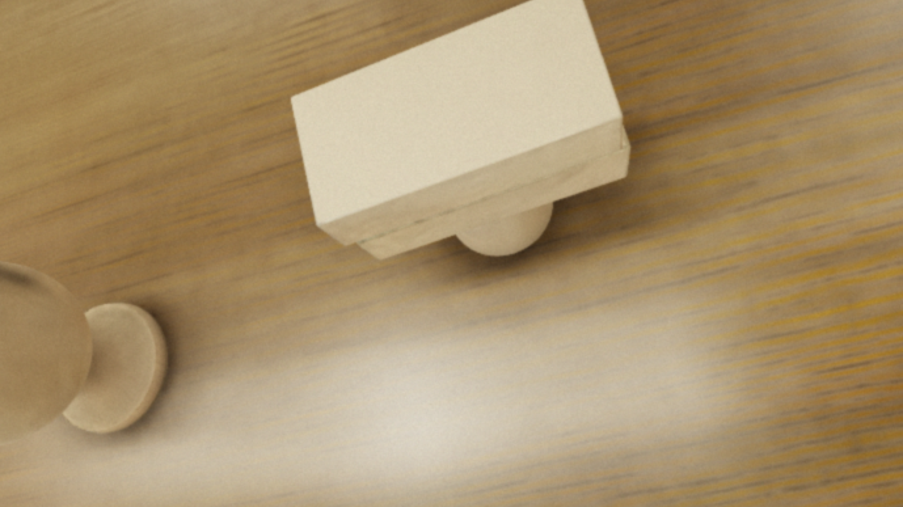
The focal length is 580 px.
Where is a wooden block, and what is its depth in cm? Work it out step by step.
Pixel: (547, 97)
Endpoints: (305, 168), (605, 63)
Apparent size = √((605 - 305)² + (168 - 63)²) = 318 px
Physical size ≈ 6.0 cm
Depth = focal length × physical size / apparent size = 580 × 6.0 / 318 = 10.9 cm
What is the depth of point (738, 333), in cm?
14.5
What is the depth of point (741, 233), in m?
0.149
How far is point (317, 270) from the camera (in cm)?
17.8
